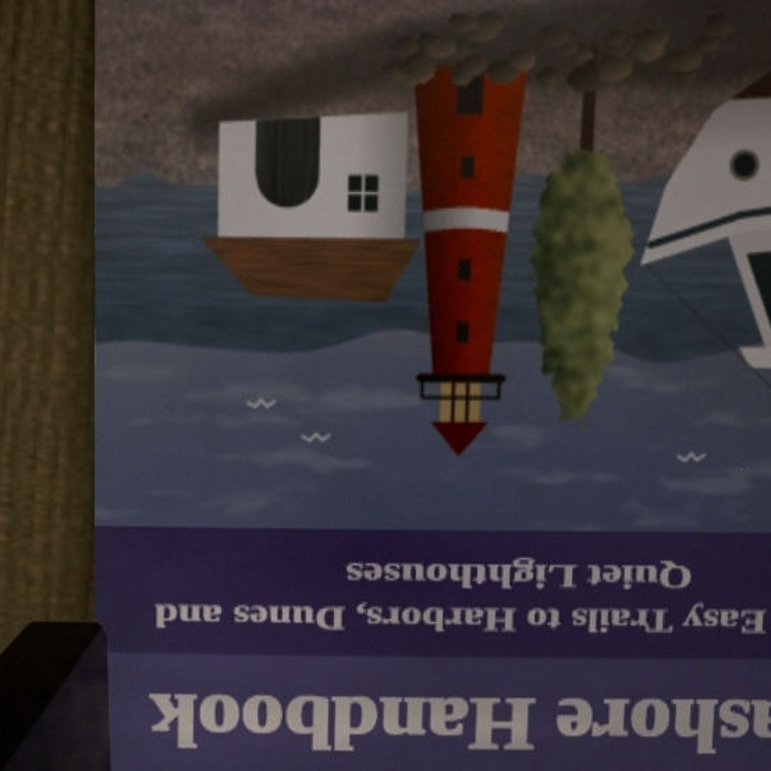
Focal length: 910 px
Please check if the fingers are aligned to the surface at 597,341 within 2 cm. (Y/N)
N

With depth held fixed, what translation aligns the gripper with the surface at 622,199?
Right: 3.5 cm, then up: 5.5 cm

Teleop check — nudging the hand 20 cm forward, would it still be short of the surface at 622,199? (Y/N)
N

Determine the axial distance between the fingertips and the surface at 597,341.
7.4 cm

